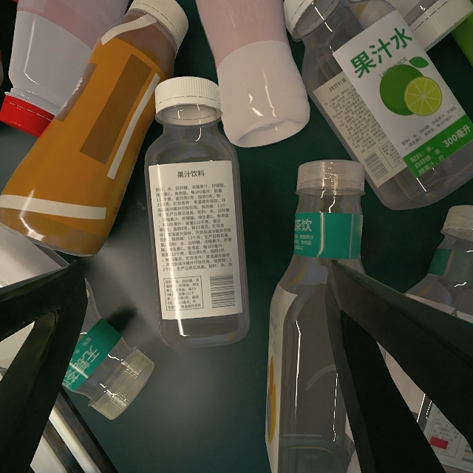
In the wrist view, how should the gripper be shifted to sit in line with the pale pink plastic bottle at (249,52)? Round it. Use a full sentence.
Pointing the fingers straight at the pale pink plastic bottle at (249,52) calls for a shift of 2 cm right and 7 cm up.
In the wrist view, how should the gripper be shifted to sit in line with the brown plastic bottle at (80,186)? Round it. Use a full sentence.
Pointing the fingers straight at the brown plastic bottle at (80,186) calls for a shift of 8 cm left and 0 cm up.
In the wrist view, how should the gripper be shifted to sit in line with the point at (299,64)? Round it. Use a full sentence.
Pointing the fingers straight at the point at (299,64) calls for a shift of 6 cm right and 6 cm up.
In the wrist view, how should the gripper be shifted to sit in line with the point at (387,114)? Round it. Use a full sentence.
Pointing the fingers straight at the point at (387,114) calls for a shift of 9 cm right and 4 cm up.
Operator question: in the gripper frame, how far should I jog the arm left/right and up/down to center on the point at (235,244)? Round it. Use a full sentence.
The sideways and vertical offset from the gripper's axis to the point at (235,244) is 1 cm right and 3 cm down.
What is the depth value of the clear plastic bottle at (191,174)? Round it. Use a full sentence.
The distance between the lens and the clear plastic bottle at (191,174) is 16 cm.
